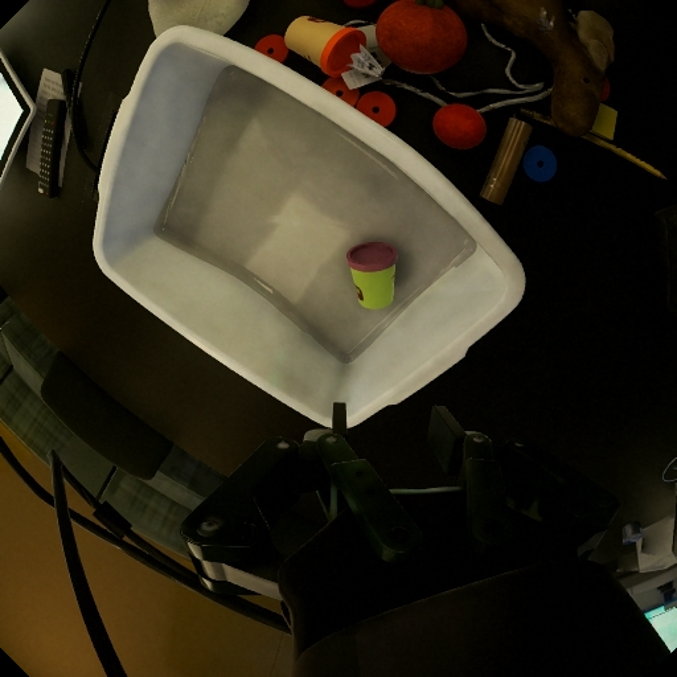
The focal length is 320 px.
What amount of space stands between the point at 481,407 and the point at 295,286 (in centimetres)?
31.5

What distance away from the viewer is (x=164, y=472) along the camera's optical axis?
144.6 cm

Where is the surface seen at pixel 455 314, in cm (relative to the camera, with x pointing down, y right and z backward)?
(-2.2, 10.4, -26.7)

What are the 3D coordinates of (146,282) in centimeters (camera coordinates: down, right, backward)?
(-6.1, -21.0, -29.7)

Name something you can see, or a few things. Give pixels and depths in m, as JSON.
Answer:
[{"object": "white plastic bin", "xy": [229, 196], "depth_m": 0.308}, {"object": "remote", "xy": [49, 169], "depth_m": 0.289}, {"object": "yellow container", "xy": [299, 33], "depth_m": 0.169}, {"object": "furniture", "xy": [68, 388], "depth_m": 0.606}, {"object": "plush toy", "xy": [422, 50], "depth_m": 0.149}]

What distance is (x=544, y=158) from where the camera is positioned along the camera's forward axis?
0.699ft

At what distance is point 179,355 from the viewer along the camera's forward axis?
0.49 metres

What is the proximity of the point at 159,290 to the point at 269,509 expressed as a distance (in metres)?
0.29

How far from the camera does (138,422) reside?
0.71m

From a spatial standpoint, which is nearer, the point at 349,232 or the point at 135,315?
the point at 349,232

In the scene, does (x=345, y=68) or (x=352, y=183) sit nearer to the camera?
(x=345, y=68)

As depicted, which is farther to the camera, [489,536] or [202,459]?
[202,459]

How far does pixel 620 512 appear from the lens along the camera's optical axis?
1.938ft

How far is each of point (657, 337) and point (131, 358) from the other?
2.972 ft

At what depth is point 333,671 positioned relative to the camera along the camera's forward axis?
2.7cm

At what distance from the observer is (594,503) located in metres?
0.07

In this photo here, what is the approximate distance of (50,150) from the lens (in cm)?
26.8

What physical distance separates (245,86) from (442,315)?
0.30m
